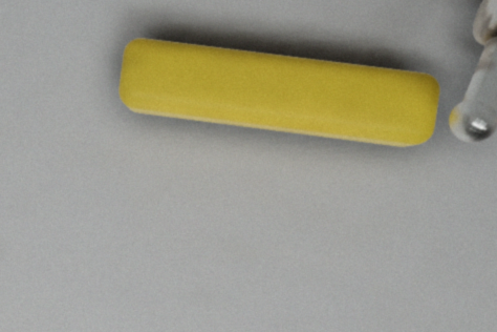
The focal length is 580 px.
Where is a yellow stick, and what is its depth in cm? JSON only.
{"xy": [388, 91], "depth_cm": 9.3}
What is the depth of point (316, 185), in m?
0.107
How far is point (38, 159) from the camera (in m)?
0.109
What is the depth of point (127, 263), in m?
0.109
